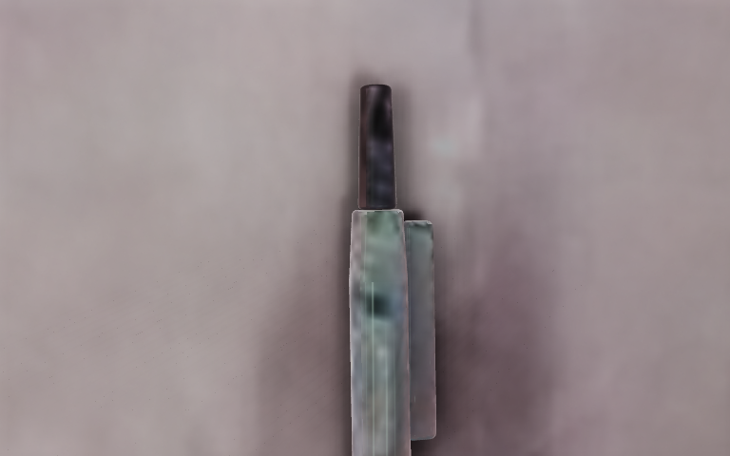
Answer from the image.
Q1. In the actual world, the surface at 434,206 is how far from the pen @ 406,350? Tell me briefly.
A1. Straight-line distance, the surface at 434,206 to the pen @ 406,350: 2.6 cm.

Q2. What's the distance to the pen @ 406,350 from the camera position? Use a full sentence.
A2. Measured from the camera, the pen @ 406,350 is 14.5 cm away.

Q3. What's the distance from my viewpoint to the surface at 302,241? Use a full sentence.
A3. The camera depth at the surface at 302,241 is 15.2 cm.

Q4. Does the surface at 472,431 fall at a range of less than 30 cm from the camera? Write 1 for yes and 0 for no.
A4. 1

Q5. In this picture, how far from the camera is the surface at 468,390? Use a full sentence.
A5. Looking through the camera, the surface at 468,390 is about 15.3 cm away.

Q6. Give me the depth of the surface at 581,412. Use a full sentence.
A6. The surface at 581,412 sits 15.2 cm from the camera.

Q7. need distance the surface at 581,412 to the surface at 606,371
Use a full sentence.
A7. As the crow flies, the surface at 581,412 to the surface at 606,371 is 0.9 cm.

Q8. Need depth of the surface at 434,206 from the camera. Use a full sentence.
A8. Measured from the camera, the surface at 434,206 is 15.2 cm away.

